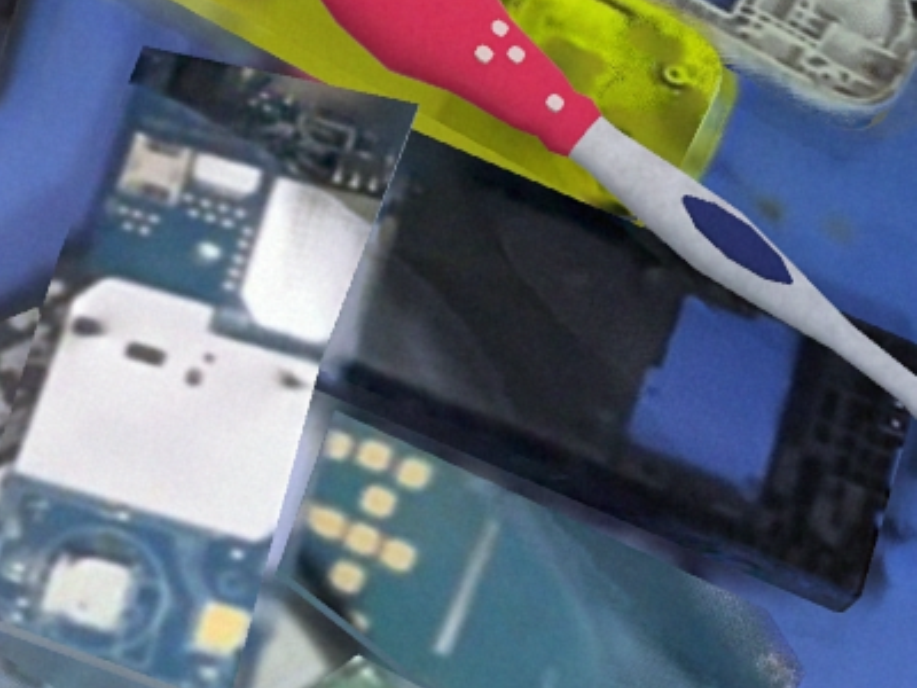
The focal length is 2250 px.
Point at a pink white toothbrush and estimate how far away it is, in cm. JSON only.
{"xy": [434, 28], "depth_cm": 36.7}
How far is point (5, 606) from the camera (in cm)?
32.5
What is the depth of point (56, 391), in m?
0.340
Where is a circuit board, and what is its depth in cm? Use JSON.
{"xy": [186, 283], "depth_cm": 35.0}
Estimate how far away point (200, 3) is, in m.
0.378
